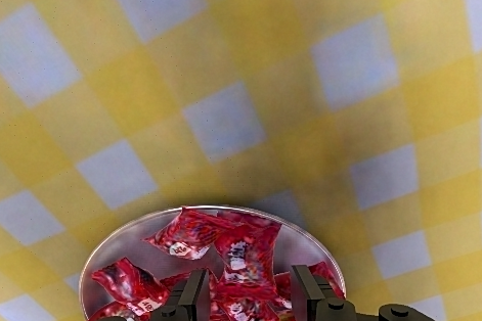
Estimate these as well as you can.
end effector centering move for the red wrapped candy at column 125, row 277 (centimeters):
left: 5.9; up: 0.2
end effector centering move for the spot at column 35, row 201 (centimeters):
left: 10.2; up: 3.8
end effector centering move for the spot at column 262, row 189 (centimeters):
right: 0.6; up: 4.4
